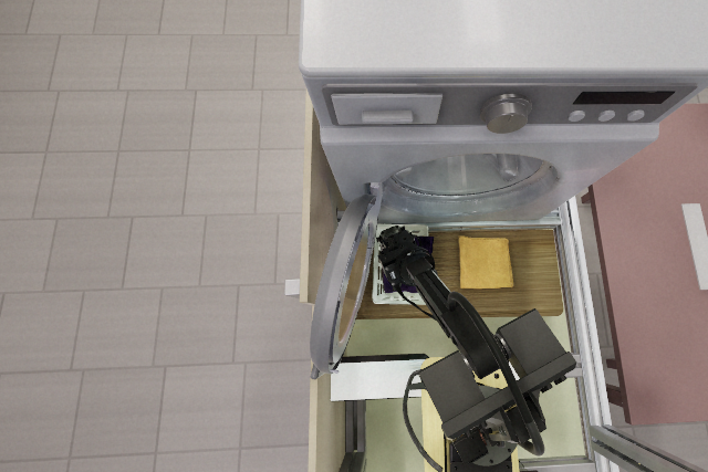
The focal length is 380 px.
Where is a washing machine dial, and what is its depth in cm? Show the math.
Pixel: (503, 106)
Opposite edges: (481, 118), (532, 108)
Size in pixels = sqrt((532 - 481)^2 + (118 - 108)^2) = 52 px
Real size ≈ 4.8 cm
Depth = focal length * real size / size in pixels = 380 * 4.8 / 52 = 35.1 cm
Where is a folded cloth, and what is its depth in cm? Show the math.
Pixel: (480, 260)
Opposite edges: (484, 237), (486, 288)
Size in pixels = sqrt((486 - 484)^2 + (288 - 237)^2) = 51 px
Real size ≈ 10.0 cm
Depth = focal length * real size / size in pixels = 380 * 10.0 / 51 = 74.5 cm
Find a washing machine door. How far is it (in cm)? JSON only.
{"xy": [339, 300], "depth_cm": 40.2}
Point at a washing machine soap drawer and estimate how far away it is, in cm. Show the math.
Pixel: (422, 105)
Opposite edges: (334, 109), (440, 108)
Size in pixels = sqrt((440 - 334)^2 + (109 - 108)^2) = 106 px
Real size ≈ 9.8 cm
Depth = focal length * real size / size in pixels = 380 * 9.8 / 106 = 35.1 cm
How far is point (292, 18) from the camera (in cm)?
188.9
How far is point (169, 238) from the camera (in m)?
1.60
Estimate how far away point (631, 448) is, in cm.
54.1
